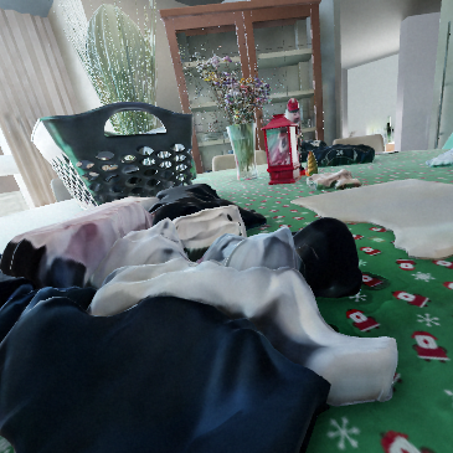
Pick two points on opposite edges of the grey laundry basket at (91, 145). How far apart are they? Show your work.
Physical size ≈ 37.3 cm
Opposite edges: (51, 164), (192, 139)
Size in pixels = √((192 - 51)² + (164 - 139)²) = 143 px
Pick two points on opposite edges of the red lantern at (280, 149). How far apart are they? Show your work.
Physical size ≈ 19.2 cm
Opposite edges: (278, 114), (283, 183)
Size in pixels = √((283 - 278)² + (183 - 114)²) = 69 px
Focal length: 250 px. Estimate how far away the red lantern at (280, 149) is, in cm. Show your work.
Depth = focal length × physical size / size in pixels = 250 × 19.2 / 69 = 69.6 cm
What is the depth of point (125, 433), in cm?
10.1
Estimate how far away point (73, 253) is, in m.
0.176
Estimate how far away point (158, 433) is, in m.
0.101
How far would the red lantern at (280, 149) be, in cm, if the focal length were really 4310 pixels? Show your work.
Depth = focal length × physical size / size in pixels = 4310 × 19.2 / 69 = 1199.3 cm
